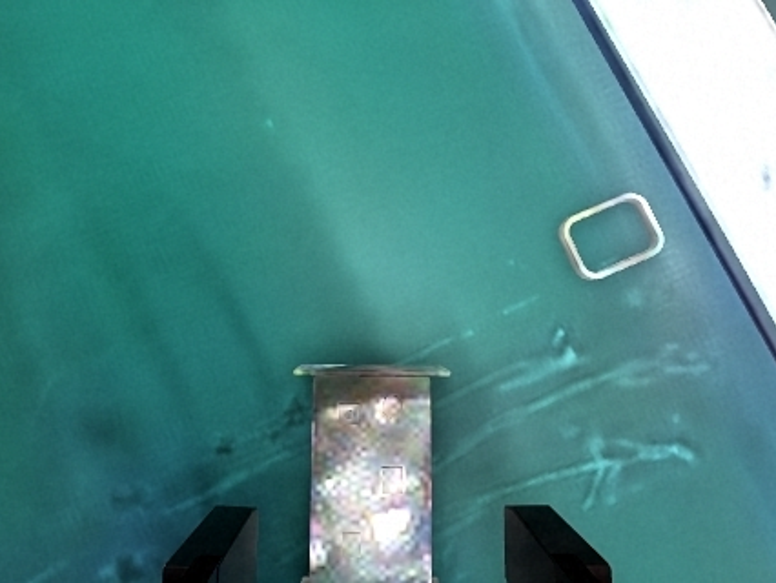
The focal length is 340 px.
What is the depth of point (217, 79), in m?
0.114
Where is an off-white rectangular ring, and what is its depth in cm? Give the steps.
Position in the image: (569, 243)
Edges: (566, 255), (655, 217)
Size in the image = √((655 - 566)² + (255 - 217)²) = 97 px
Real size ≈ 3.1 cm
Depth = focal length · real size / size in the image = 340 · 3.1 / 97 = 10.9 cm
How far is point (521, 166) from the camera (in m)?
0.112
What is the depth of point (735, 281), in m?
0.107
